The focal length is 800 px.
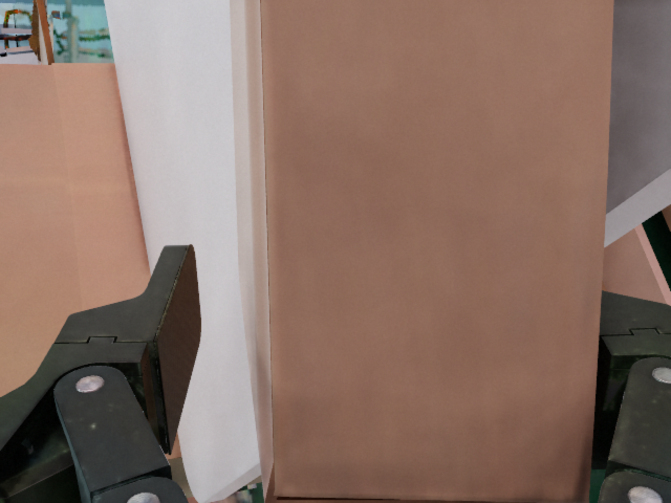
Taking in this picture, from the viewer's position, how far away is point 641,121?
17.4 cm

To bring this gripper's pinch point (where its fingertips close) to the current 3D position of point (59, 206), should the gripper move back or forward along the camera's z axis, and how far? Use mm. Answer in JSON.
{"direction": "forward", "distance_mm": 548}

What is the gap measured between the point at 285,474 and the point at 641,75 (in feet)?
0.38

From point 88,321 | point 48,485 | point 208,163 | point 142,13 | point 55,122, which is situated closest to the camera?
point 48,485

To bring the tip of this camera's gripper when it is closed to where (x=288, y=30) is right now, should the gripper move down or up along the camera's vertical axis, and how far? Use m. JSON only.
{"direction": "up", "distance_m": 0.033}

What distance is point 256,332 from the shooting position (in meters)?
0.13

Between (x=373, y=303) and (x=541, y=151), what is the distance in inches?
1.26

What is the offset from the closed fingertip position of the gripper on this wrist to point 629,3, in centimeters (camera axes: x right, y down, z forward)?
(5.8, -5.8, 0.5)

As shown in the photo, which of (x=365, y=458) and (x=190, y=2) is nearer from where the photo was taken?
(x=365, y=458)

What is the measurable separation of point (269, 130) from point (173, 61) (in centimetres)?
48.5

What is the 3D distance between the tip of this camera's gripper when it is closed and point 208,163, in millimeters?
354

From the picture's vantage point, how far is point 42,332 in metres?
0.67

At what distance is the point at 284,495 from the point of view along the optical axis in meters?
0.12

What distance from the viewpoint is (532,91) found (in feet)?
0.37

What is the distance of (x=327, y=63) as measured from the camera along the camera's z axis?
0.11m

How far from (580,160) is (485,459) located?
0.152 ft

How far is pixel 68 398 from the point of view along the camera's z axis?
11.1 cm

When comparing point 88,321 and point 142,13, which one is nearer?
point 88,321

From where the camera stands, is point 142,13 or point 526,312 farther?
point 142,13

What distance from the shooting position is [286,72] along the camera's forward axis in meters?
0.11

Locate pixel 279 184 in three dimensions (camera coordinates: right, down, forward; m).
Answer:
(-0.008, -0.009, 0.111)

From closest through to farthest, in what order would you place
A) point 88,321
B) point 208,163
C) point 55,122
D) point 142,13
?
point 88,321 < point 208,163 < point 142,13 < point 55,122

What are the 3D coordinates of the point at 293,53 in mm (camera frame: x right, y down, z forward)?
(-6, -27, 108)

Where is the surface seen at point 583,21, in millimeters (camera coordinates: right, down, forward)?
(34, -32, 111)

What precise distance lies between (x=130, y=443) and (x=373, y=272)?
4.0 cm

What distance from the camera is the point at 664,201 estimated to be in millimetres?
187

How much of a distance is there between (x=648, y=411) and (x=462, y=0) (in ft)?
0.20
